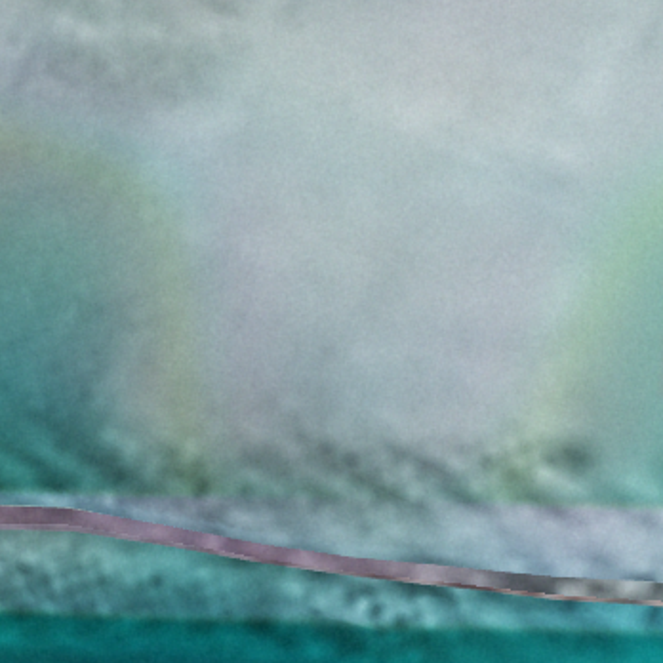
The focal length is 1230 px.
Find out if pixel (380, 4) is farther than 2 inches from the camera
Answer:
yes
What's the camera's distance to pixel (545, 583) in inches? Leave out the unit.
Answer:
3.9
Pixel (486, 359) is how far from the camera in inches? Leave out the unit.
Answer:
3.9
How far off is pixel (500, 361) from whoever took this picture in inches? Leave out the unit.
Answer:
3.9
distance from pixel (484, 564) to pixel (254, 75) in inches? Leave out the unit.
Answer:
1.8
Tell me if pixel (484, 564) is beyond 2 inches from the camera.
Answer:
yes
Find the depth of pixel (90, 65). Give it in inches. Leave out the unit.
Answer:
4.2
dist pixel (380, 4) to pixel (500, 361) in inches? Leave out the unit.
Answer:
1.2
